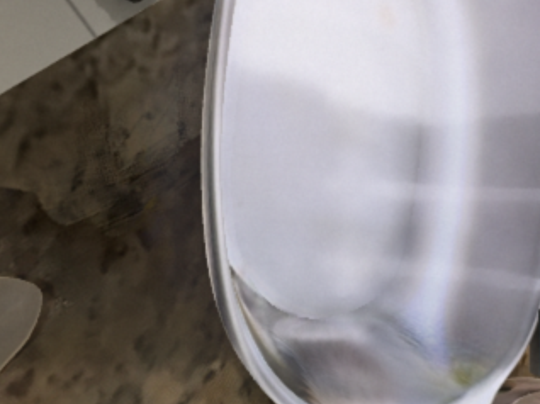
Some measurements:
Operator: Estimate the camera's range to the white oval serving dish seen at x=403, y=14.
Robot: 19.8 centimeters.
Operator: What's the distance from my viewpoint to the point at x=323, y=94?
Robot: 18.0 centimeters.
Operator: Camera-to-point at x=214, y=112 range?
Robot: 10.7 centimeters.
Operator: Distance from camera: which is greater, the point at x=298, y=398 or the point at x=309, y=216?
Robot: The point at x=309, y=216.
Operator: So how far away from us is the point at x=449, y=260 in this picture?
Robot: 18.8 centimeters.
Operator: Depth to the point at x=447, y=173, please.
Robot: 19.7 centimeters.
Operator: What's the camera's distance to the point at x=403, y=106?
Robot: 19.8 centimeters.
